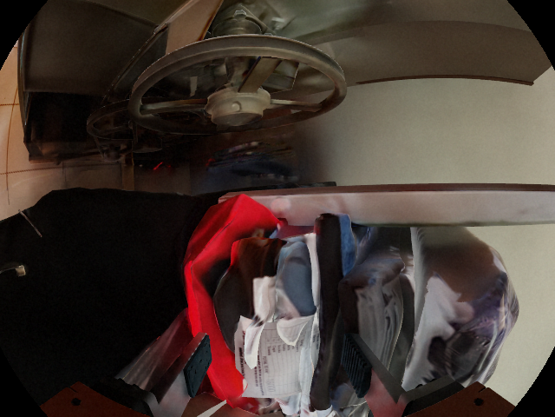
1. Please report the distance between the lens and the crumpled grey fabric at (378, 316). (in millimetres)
110
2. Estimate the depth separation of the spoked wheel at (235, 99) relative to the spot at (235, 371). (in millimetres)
137
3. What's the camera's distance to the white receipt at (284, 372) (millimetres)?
137
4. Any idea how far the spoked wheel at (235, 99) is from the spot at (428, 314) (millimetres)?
331
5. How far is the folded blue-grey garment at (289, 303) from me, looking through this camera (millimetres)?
132
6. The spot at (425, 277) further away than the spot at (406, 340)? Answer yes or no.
yes
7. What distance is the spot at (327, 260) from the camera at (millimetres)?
137
